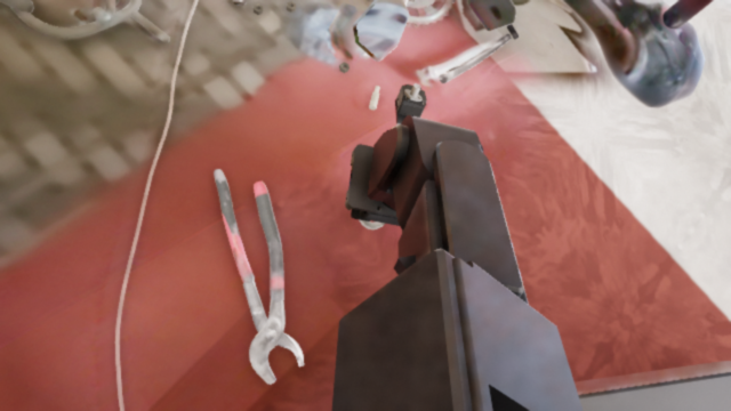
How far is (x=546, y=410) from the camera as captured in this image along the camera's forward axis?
0.246m

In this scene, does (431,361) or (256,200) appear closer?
(431,361)

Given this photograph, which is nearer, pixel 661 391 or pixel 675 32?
pixel 661 391

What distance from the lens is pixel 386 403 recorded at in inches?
9.46

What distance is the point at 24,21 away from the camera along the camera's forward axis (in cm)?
61.1

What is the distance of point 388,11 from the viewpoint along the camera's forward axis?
0.686 m

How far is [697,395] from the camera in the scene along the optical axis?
1.380 ft

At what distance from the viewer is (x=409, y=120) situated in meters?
0.460

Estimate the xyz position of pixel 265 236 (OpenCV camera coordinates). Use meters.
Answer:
(-0.109, 0.034, 0.610)

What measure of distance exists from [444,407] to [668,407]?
0.285m

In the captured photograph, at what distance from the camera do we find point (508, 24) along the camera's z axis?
78.5 centimetres

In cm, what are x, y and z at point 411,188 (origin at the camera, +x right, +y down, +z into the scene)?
(3.4, -1.2, 41.8)

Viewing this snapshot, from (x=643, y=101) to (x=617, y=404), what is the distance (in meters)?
0.504

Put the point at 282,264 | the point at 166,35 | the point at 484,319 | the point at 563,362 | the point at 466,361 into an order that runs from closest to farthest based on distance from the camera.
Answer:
the point at 466,361 → the point at 484,319 → the point at 563,362 → the point at 282,264 → the point at 166,35

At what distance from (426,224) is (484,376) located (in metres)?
0.138

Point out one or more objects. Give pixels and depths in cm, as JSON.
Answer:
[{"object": "brake caliper", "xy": [101, 19], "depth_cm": 62.8}, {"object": "bicycle crankset", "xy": [388, 16], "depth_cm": 68.4}]

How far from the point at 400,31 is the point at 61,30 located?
1.252 feet

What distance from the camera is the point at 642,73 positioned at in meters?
0.737
